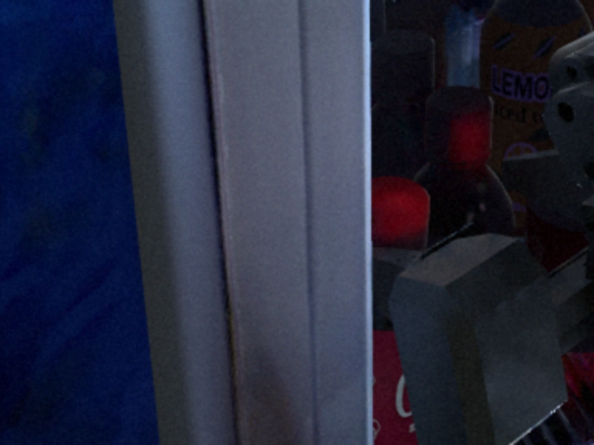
> How far into the scene is the spot at pixel (87,254), counting from the camera? Report lengths in cm.
20.3 cm
> Range to the spot at pixel (549,226)? Report lengths in cm.
56.4 cm
> Which is closer to the camera if you compare the spot at pixel (539,19) and the spot at pixel (5,10)?
The spot at pixel (5,10)
> Give me the depth of the spot at pixel (8,336). Report lengths in cm.
19.4 cm
